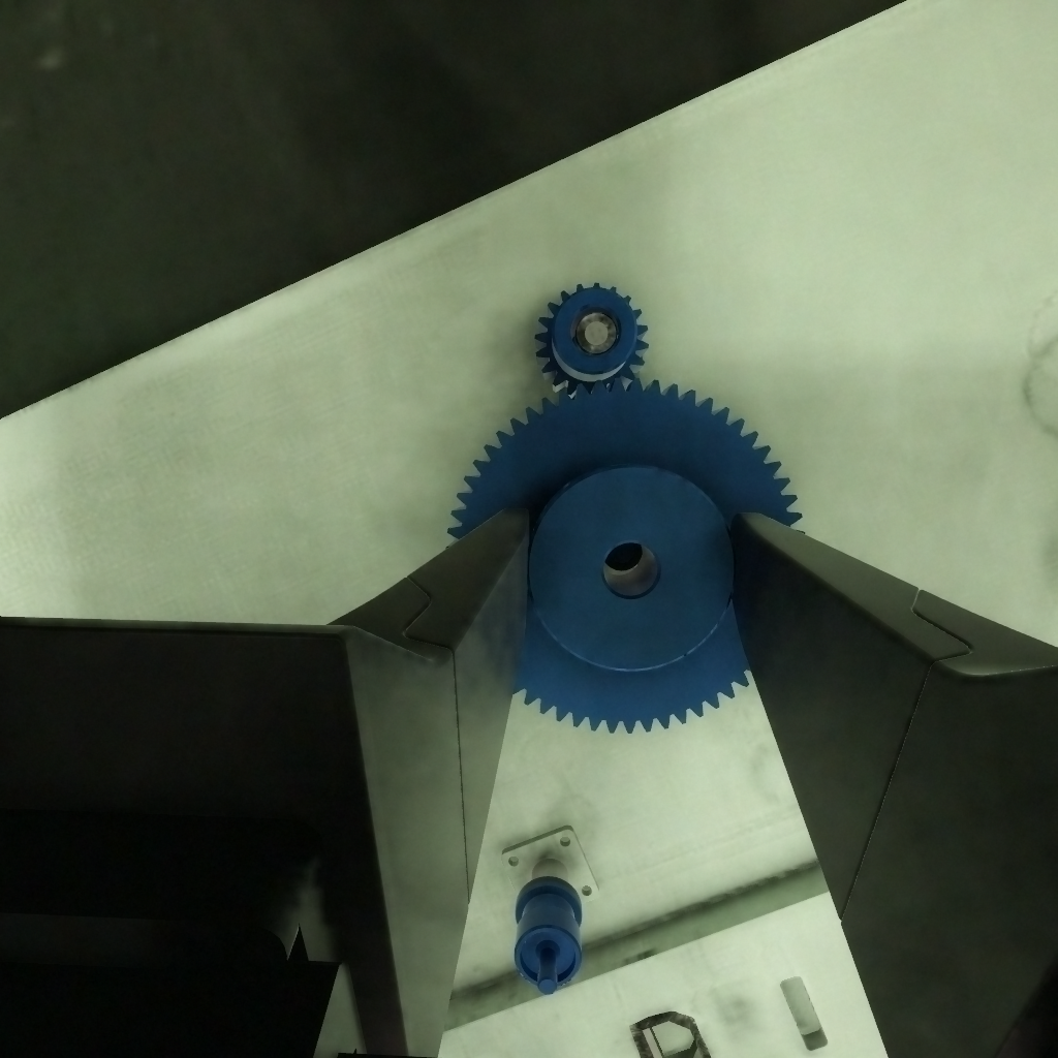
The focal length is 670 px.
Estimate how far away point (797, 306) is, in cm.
13.7
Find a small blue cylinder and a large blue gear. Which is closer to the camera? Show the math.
Small blue cylinder: pixel (548, 906), depth ≈ 12.8 cm
Large blue gear: pixel (676, 511), depth ≈ 10.5 cm
Comparison: 10.5 < 12.8
Closer: large blue gear
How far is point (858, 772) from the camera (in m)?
0.072
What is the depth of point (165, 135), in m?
0.146
